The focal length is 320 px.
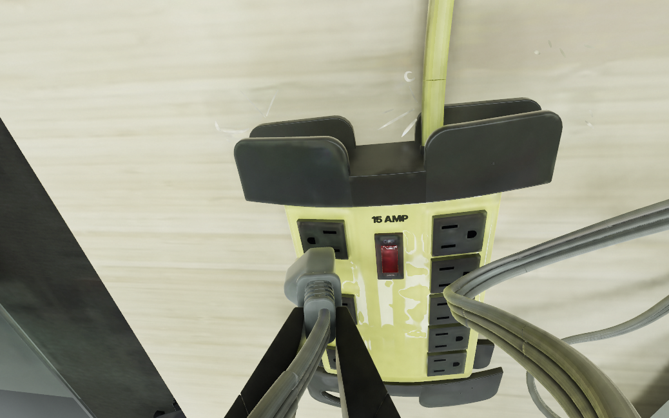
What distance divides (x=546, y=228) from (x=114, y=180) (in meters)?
0.297

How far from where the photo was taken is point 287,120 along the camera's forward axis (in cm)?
19.0

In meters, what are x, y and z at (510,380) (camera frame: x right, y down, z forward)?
(0.166, 0.162, 0.289)

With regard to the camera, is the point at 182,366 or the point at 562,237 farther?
the point at 182,366

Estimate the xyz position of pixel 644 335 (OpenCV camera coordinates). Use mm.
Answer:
(242, 99, 241)

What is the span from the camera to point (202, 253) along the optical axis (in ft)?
0.830

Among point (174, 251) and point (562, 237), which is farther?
point (174, 251)

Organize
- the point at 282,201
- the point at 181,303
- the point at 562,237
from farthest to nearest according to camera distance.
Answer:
the point at 181,303 → the point at 282,201 → the point at 562,237

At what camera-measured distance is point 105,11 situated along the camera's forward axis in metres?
0.173

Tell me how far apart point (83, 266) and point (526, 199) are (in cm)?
186.0

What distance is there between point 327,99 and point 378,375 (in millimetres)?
146

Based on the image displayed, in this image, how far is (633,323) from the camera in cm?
18.8

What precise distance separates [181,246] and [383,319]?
0.544ft

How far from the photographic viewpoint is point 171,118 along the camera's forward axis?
19.9cm

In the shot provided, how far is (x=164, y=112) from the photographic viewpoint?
197 mm

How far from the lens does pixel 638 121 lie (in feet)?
0.550

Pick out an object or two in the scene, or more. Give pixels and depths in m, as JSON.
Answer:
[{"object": "gray cord", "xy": [591, 391], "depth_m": 0.041}]

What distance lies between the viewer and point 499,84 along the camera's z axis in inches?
6.57
